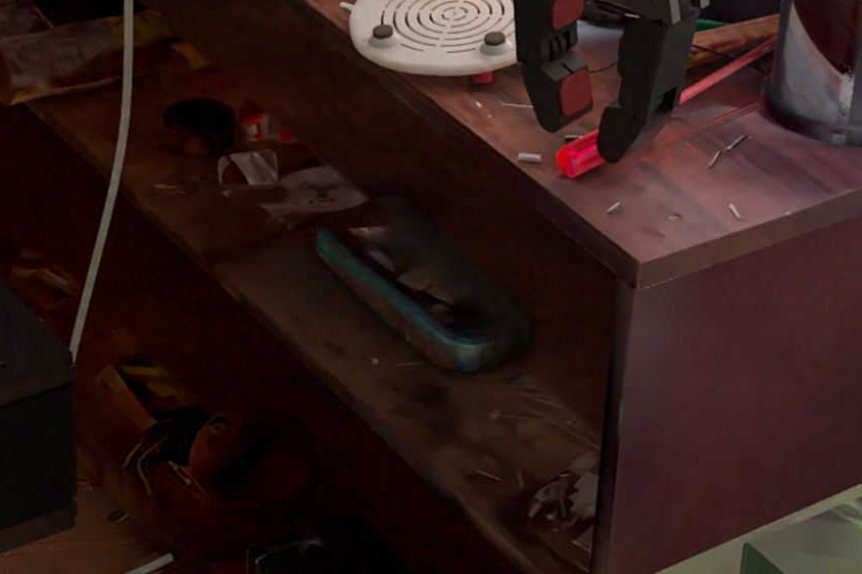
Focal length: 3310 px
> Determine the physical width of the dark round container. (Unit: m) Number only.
0.07
